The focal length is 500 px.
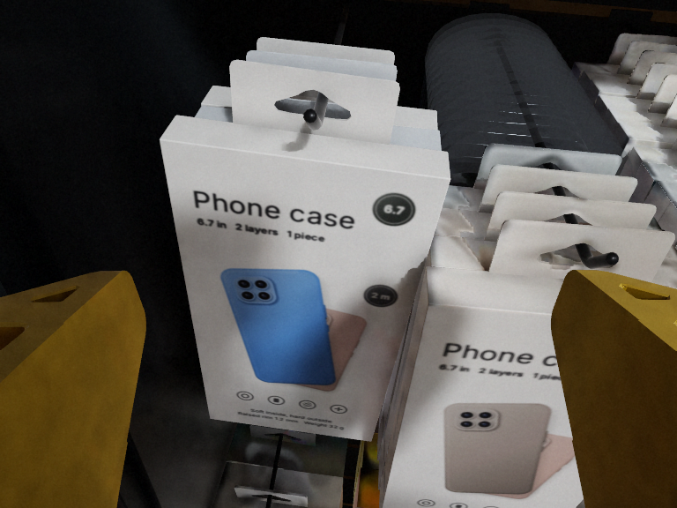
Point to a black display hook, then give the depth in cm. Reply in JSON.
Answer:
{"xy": [312, 120], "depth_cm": 12.2}

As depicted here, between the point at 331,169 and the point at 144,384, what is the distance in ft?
0.477

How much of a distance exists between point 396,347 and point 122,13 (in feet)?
0.527

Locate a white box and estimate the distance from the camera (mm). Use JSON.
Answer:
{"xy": [264, 233], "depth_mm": 170}

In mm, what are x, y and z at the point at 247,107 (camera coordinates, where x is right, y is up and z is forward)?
(-28, 45, 154)

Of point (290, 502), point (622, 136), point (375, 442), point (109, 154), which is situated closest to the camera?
point (109, 154)

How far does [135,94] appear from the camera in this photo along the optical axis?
0.190 m

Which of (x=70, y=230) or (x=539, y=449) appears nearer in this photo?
(x=70, y=230)

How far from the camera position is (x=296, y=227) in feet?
0.548

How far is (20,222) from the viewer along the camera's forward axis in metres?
0.143

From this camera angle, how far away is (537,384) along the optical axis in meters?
0.172

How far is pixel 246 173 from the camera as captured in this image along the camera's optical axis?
0.154m

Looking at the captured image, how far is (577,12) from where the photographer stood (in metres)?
0.338

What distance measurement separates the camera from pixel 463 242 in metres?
0.172

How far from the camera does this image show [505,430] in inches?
7.65

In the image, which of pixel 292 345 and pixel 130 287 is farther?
pixel 292 345

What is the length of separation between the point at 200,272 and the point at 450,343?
0.310ft

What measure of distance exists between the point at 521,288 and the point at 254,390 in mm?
142

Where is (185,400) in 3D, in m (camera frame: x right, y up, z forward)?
(-0.089, -0.086, 0.291)
